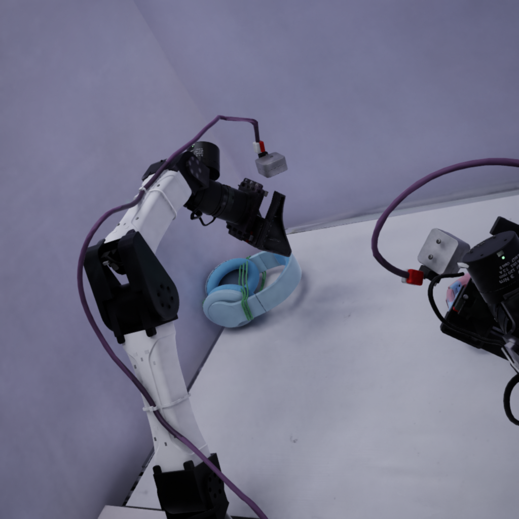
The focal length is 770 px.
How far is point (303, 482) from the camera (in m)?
1.132
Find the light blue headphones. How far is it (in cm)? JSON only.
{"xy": [222, 294], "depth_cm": 148.6}
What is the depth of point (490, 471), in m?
0.992
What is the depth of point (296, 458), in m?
1.176
